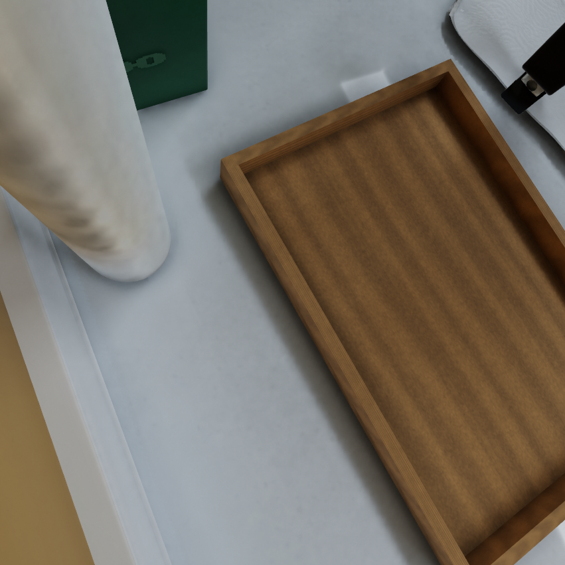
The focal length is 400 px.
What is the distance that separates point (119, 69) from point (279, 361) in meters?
0.185

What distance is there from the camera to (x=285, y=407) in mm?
248

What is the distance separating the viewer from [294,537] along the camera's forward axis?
0.234 m

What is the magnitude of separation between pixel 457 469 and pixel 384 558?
70 millimetres

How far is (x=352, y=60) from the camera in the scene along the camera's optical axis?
1.011ft

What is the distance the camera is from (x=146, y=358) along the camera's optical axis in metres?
0.239

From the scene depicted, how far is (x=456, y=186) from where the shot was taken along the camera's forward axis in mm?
292

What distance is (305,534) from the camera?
23.6 centimetres

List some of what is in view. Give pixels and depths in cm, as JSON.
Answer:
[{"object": "wooden tray", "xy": [554, 510], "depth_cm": 23.9}]

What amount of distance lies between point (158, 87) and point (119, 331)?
0.159 m

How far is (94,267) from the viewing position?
0.221 meters

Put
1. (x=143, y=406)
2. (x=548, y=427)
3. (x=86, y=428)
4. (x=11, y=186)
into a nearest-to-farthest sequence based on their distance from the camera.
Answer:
(x=11, y=186) < (x=86, y=428) < (x=143, y=406) < (x=548, y=427)

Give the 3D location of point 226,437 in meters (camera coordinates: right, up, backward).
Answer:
(-0.034, -0.093, -0.238)

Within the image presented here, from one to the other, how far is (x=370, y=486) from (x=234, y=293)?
0.482ft

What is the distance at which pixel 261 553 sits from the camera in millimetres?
229

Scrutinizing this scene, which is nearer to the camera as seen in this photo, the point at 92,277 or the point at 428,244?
the point at 92,277

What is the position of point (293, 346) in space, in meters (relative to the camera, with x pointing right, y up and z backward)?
(0.007, -0.041, -0.256)

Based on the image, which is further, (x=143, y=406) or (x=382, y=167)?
(x=382, y=167)
